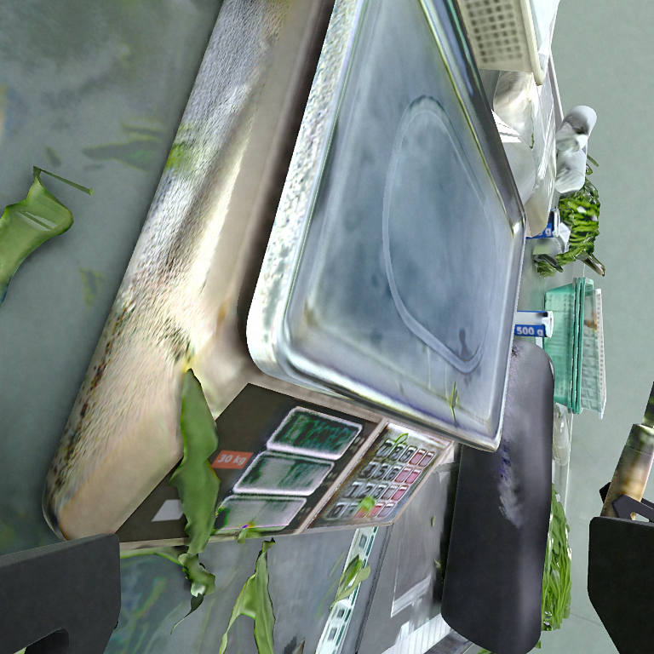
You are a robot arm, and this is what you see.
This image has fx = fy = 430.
- Camera-to-green leaf near <201, 505> range?
- 0.210 m
- How far into the scene is point <61, 402>, counting from the camera?
- 0.198 m
- depth from camera for the weighing scale platform near <396, 338>
- 0.233 m
- checking depth order, point <393, 503> or point <639, 199> nearer the camera?
- point <393, 503>
- Check whether point <584, 349> lies at a greater depth than the loose leaf near <250, 605>. Write 1 for yes and 0 for no.
- 1
- Measure the loose leaf near <250, 605> to the weighing scale platform near <396, 338>, straight line.
- 0.210 m
- For this photo, is point <266, 356> or point <85, 199> closer to the camera?
- point <266, 356>
- Find the depth of point <486, 438>.
- 0.376 m
